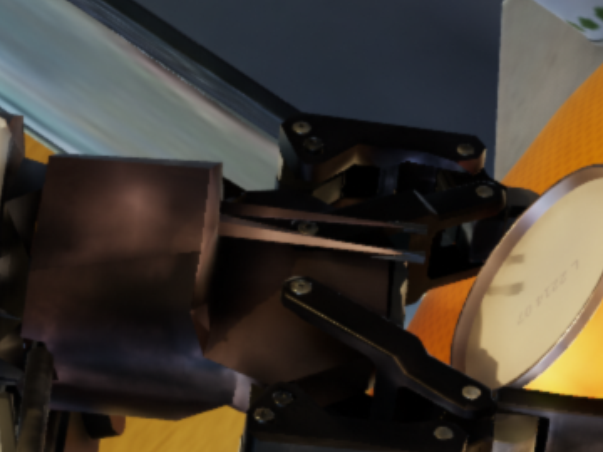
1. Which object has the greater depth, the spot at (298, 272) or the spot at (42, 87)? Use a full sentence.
Of the spot at (298, 272) and the spot at (42, 87), the one farther from the camera is the spot at (42, 87).
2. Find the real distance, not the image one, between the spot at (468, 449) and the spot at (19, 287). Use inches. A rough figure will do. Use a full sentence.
The spot at (19, 287) lies at a distance from the spot at (468, 449) of about 5 inches.
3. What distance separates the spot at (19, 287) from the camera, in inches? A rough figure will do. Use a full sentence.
In camera coordinates, the spot at (19, 287) has a depth of 42 inches.
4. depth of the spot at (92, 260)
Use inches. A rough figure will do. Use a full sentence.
The range from the camera to the spot at (92, 260) is 42 inches.
